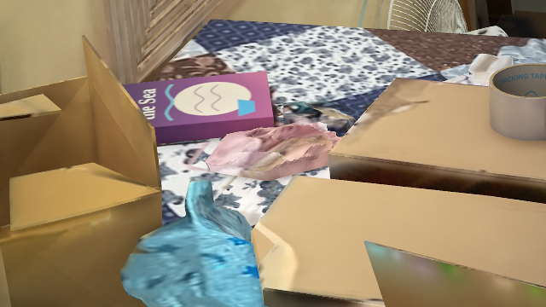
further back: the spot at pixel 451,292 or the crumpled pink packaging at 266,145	The crumpled pink packaging at 266,145
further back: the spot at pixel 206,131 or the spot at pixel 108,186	The spot at pixel 206,131
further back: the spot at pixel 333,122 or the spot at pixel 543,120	The spot at pixel 333,122
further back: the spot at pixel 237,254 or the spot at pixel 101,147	The spot at pixel 101,147
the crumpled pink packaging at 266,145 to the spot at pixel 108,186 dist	0.38 meters
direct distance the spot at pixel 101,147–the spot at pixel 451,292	0.58 meters
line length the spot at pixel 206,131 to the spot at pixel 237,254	0.49 meters
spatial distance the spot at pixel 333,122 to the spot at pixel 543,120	0.39 meters
